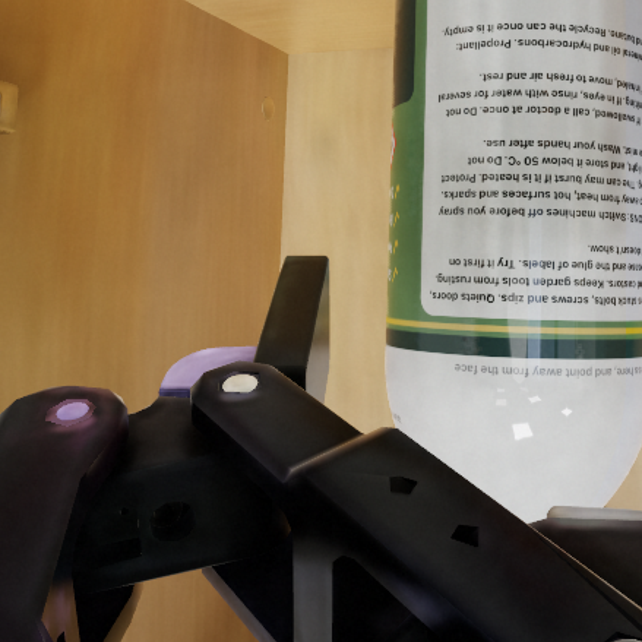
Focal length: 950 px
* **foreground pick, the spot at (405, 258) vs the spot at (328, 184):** spot at (405, 258)
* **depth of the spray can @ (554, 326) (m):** 0.199
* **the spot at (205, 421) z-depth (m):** 0.113
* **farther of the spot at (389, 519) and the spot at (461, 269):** spot at (461, 269)
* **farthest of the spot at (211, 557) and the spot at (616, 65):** spot at (616, 65)
